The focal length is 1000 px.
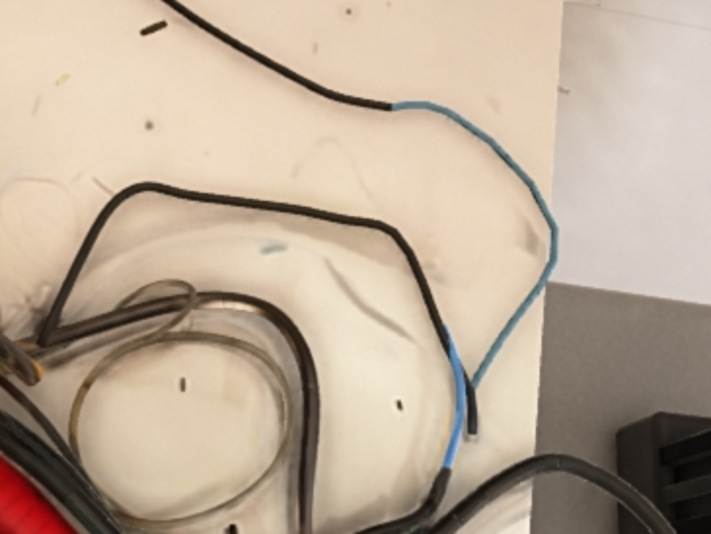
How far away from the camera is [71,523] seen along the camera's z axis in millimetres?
291

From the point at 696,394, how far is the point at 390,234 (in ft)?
2.523

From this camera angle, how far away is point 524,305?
14.10 inches

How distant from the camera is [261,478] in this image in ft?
1.008

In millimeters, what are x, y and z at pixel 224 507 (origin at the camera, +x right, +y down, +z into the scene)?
(-40, 74, 304)

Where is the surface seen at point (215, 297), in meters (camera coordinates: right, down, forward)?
(-0.047, 0.010, 0.330)

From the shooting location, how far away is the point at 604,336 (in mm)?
1031

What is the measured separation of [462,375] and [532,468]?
0.127 ft

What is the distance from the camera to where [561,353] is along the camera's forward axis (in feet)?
3.325

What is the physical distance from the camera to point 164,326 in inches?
12.63

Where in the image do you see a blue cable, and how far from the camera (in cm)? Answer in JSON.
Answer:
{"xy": [552, 262], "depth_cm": 36.7}

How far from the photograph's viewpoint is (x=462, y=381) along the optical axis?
339 millimetres

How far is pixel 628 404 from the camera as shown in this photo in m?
1.011
